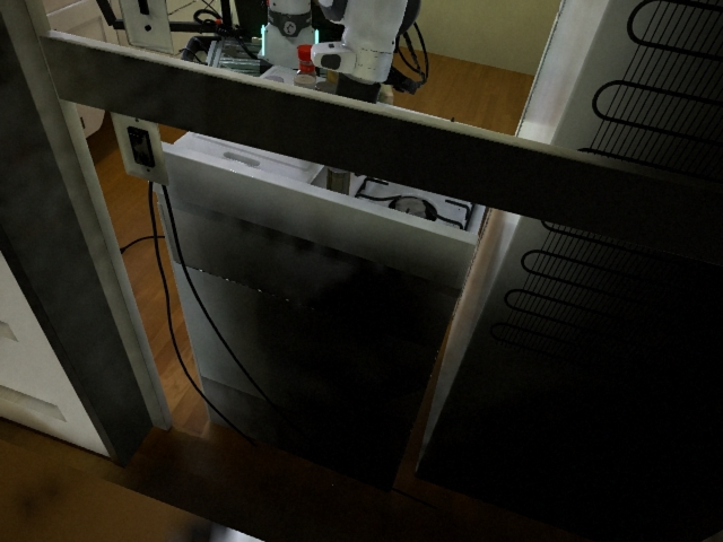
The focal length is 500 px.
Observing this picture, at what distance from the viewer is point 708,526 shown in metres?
1.212

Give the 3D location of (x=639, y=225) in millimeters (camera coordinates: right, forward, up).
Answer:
(365, 659, 60)

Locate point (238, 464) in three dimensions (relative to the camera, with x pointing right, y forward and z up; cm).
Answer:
(-37.0, 151.8, -58.5)

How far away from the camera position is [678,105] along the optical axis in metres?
0.620

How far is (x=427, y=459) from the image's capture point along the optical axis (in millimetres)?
1418

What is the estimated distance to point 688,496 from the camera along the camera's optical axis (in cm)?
115.5

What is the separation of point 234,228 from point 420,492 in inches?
40.22

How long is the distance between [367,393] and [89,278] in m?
0.668

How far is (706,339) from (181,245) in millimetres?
992

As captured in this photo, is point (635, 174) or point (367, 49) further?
point (367, 49)

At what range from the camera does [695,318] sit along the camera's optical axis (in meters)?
0.815

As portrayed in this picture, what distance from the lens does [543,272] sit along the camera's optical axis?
854 mm

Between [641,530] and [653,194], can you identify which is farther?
[641,530]

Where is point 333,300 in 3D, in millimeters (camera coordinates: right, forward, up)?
(-55, 1000, -59)

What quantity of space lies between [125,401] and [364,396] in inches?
26.74

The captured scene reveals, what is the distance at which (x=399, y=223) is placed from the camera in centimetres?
79.9

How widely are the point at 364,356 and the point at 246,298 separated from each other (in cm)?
28.4

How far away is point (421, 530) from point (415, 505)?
70 mm

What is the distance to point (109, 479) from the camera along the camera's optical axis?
4.754ft

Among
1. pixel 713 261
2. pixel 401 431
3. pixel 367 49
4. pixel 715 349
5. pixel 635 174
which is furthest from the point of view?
pixel 401 431

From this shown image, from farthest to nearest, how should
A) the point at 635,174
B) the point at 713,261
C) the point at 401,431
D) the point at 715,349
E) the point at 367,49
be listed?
the point at 401,431, the point at 715,349, the point at 367,49, the point at 713,261, the point at 635,174

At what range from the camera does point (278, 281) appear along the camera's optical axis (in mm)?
1020

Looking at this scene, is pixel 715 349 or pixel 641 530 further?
pixel 641 530
